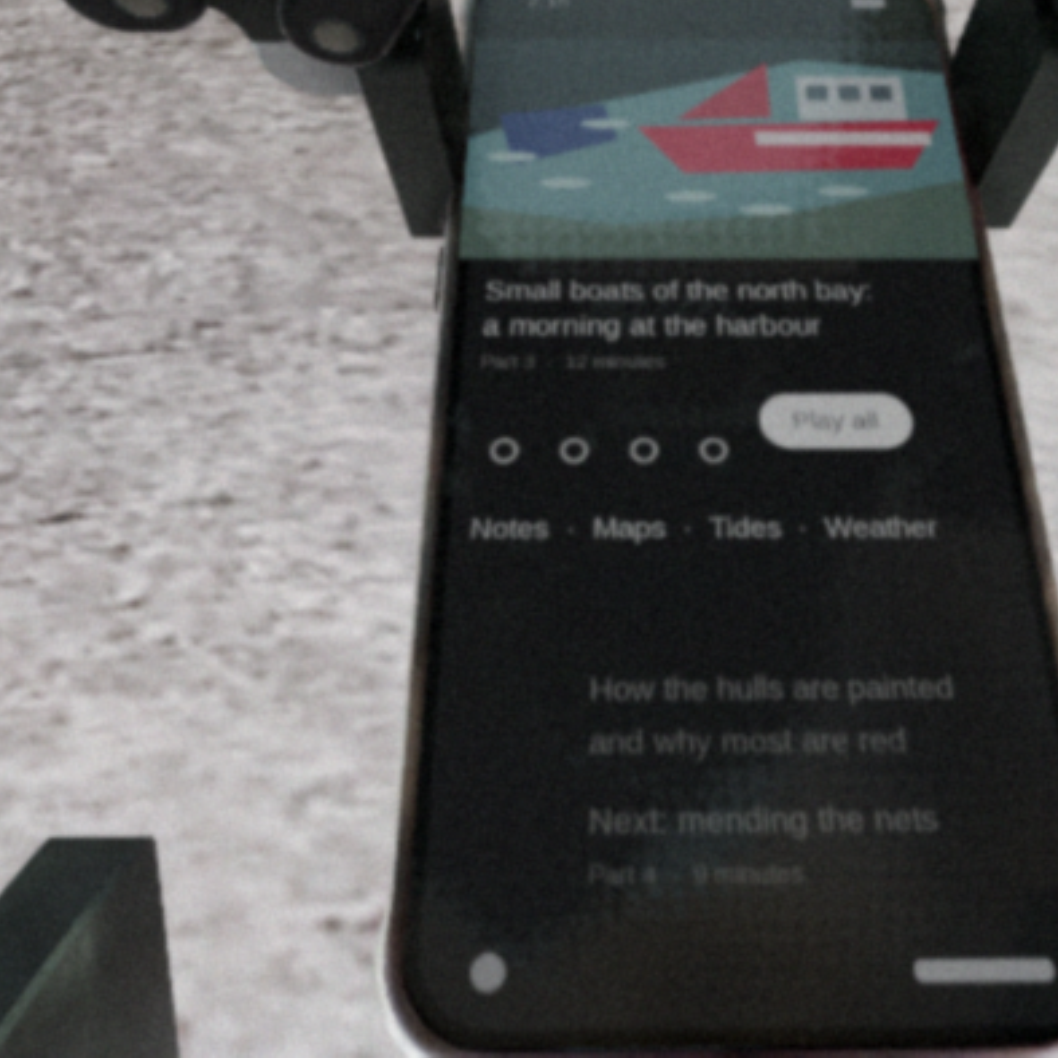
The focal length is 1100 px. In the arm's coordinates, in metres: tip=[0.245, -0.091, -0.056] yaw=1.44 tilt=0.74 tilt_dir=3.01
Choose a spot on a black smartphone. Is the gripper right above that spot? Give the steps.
Black smartphone: pixel (726, 506)
Going straight down, the gripper lands at: (682, 850)
Error right in the picture ~ 0.006 m
Error up in the picture ~ 0.036 m
Picture right, in the arm's axes = (cos(yaw), sin(yaw)) = (cos(1.44), sin(1.44)) = (0.130, 0.991)
Picture up, in the arm's axes = (-sin(yaw), cos(yaw)) = (-0.991, 0.130)
Move = error right * picture right + error up * picture up = 0.006 * (0.130, 0.991) + 0.036 * (-0.991, 0.130) = (-0.035, 0.011) m
New position = tip + move = (0.245, -0.091) + (-0.035, 0.011) = (0.210, -0.080) m
Distance to move = sqrt((-0.035)**2 + 0.011**2) = 0.037 m
Lined up (within 0.02 m)? 0.037 >= 0.02, so no
